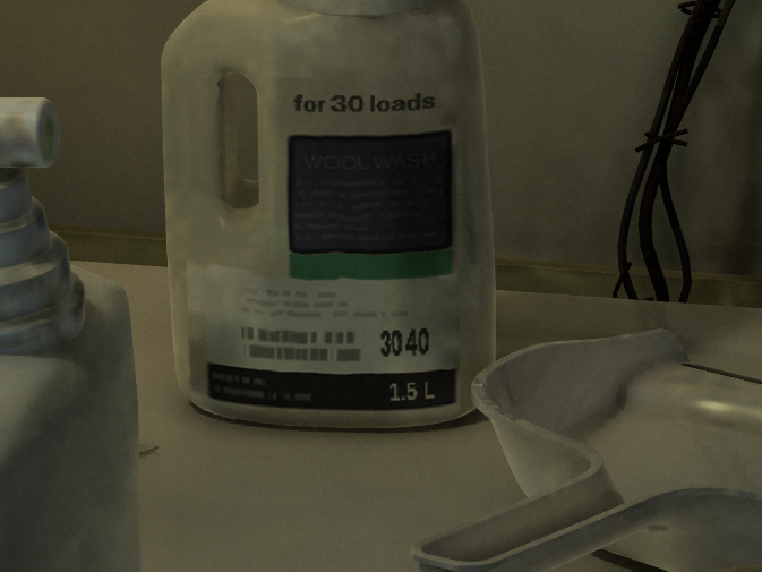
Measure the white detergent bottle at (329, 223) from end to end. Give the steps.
Real size ≈ 16.2 cm
Opposite edges: (321, 13), (337, 426)
Size in the image = sqrt((337 - 321)^2 + (426 - 13)^2) = 413 px
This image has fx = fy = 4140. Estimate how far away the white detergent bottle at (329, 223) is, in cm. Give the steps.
Depth = focal length * real size / size in the image = 4140 * 16.2 / 413 = 162.4 cm
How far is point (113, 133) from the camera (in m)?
1.85
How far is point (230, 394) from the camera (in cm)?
157.5
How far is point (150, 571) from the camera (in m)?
1.46
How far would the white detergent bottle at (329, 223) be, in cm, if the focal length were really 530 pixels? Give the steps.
Depth = focal length * real size / size in the image = 530 * 16.2 / 413 = 20.8 cm
